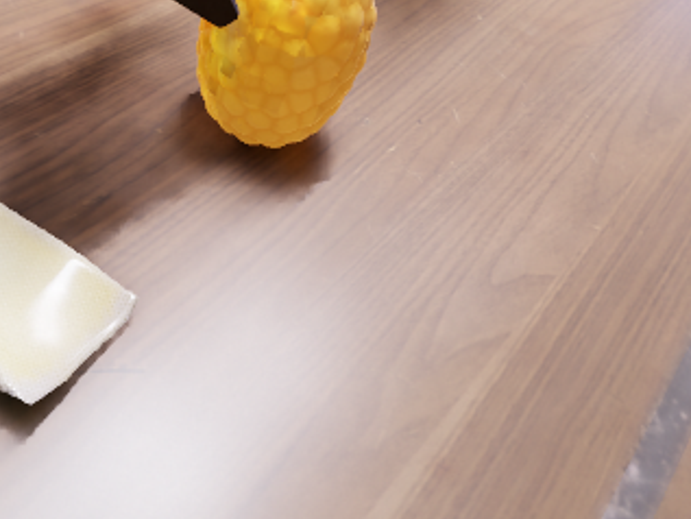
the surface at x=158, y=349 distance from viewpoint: 31 centimeters
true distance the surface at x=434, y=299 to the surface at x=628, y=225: 15 centimeters
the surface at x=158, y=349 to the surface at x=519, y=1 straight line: 44 centimeters
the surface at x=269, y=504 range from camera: 28 centimeters
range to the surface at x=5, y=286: 29 centimeters
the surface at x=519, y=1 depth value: 64 centimeters
